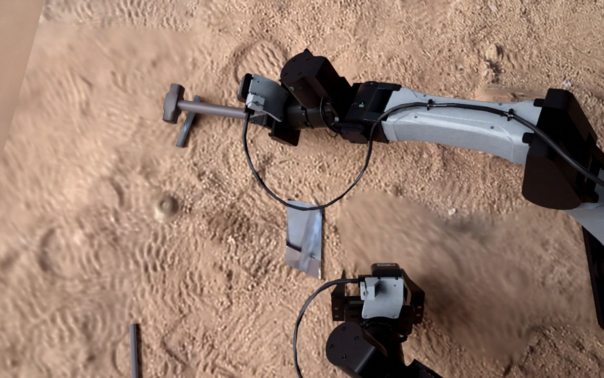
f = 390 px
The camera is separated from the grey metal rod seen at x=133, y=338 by 662 mm.
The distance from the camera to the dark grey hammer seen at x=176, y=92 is 749 mm.
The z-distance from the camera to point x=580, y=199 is 455 mm.
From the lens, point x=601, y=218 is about 506 mm away.
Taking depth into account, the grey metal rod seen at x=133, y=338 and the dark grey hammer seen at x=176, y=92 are 447 mm apart.
